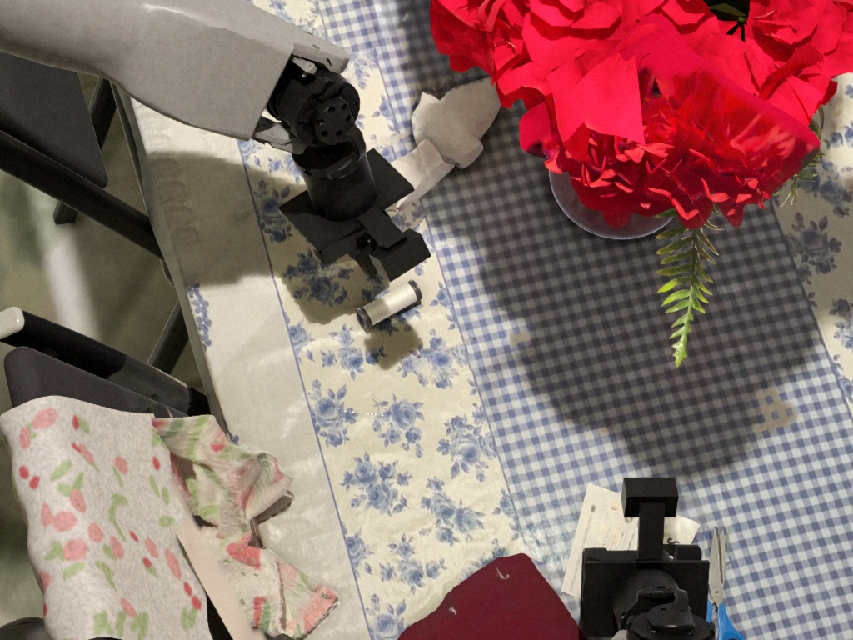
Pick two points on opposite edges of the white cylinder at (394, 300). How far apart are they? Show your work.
True span ≈ 6.1 cm
Edge pixels: (359, 320), (418, 287)
Span in pixels = √((418 − 359)² + (320 − 287)²) = 68 px
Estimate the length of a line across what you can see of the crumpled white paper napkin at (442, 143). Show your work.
True span ≈ 6.7 cm
Edge pixels: (412, 130), (476, 159)
Span in pixels = √((476 − 412)² + (159 − 130)²) = 70 px
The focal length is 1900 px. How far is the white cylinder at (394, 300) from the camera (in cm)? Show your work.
Depth = focal length × true span / span in pixels = 1900 × 6.1 / 68 = 170.4 cm
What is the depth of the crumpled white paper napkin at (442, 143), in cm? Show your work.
Depth = focal length × true span / span in pixels = 1900 × 6.7 / 70 = 181.9 cm
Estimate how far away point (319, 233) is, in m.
1.63
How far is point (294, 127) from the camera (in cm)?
153.2
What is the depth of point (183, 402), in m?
1.83
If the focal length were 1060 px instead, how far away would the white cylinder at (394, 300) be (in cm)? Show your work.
Depth = focal length × true span / span in pixels = 1060 × 6.1 / 68 = 95.1 cm
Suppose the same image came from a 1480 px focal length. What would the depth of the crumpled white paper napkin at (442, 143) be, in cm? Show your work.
Depth = focal length × true span / span in pixels = 1480 × 6.7 / 70 = 141.7 cm
